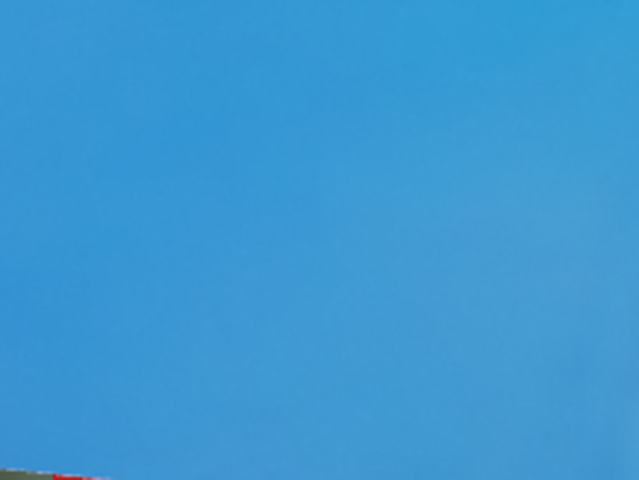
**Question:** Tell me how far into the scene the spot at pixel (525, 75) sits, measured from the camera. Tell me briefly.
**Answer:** The range from the camera to the spot at pixel (525, 75) is 5.4 inches.

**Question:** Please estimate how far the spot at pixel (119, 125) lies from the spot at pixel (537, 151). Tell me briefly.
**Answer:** Going straight from the spot at pixel (119, 125) to the spot at pixel (537, 151) covers 2.0 inches.

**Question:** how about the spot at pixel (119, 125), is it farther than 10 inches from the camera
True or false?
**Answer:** false

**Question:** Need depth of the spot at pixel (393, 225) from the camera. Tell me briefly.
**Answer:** Seen from the camera, the spot at pixel (393, 225) lies at a depth of 6.0 inches.

